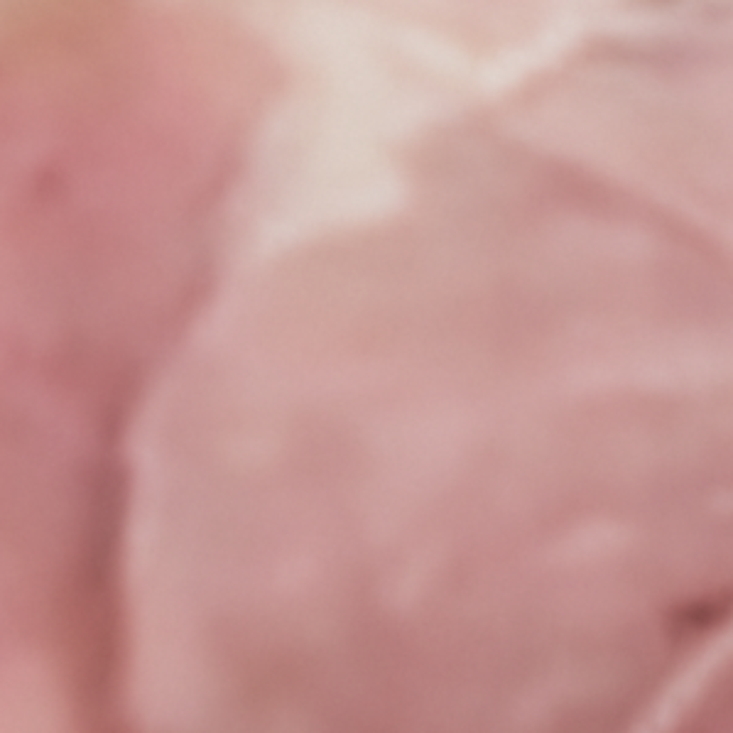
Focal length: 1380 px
Relative to the camera, the pink pork slab at 263,427 sits at a depth of 9.6 centimetres.
Relative to the camera, the point at 420,126 sits at a depth of 9.5 centimetres.
Relative to the camera, the point at 329,246 sits at a depth of 9.6 centimetres.
